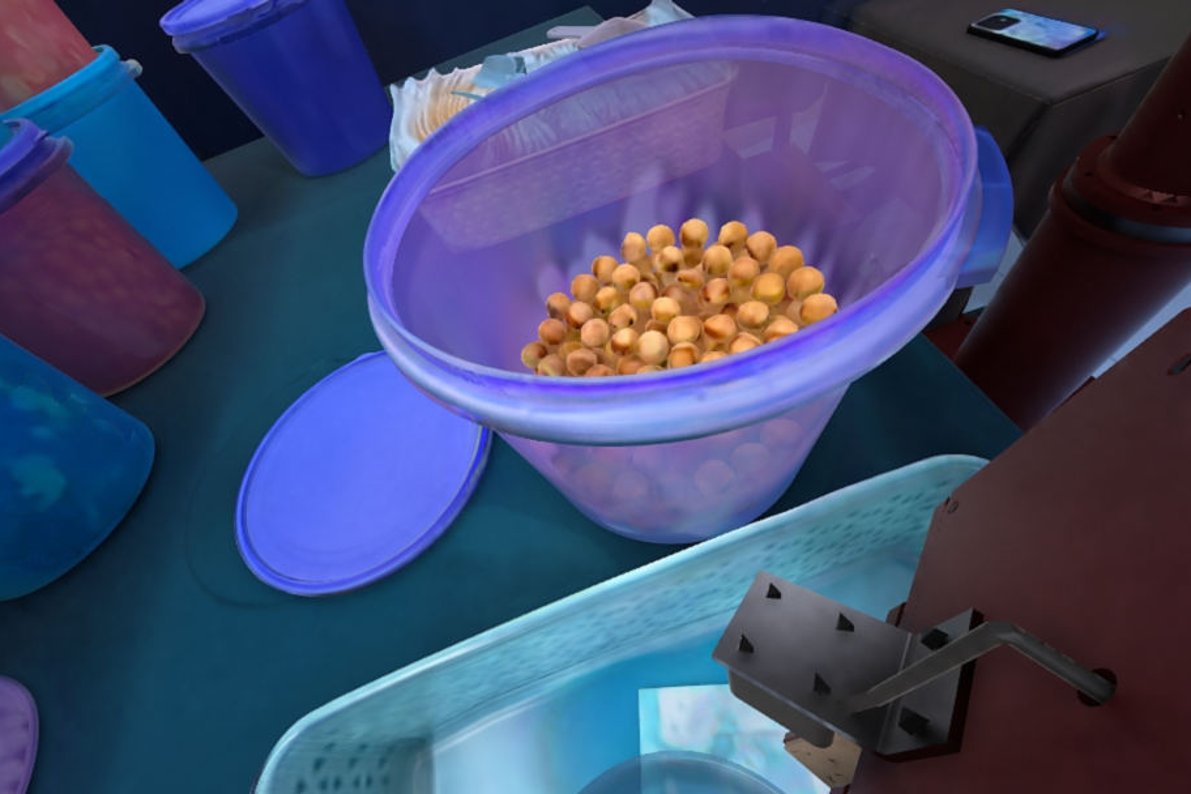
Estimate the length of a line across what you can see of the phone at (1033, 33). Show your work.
Physical size ≈ 15.9 cm
Endpoints: (978, 20), (1081, 45)
Size in pixels = √((1081 - 978)² + (45 - 20)²) = 106 px
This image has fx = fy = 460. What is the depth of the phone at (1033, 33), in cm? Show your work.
Depth = focal length × physical size / size in pixels = 460 × 15.9 / 106 = 69.0 cm
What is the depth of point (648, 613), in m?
0.210
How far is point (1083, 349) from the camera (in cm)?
48.9
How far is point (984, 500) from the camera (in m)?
0.114
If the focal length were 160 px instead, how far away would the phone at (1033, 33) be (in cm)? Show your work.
Depth = focal length × physical size / size in pixels = 160 × 15.9 / 106 = 24.0 cm
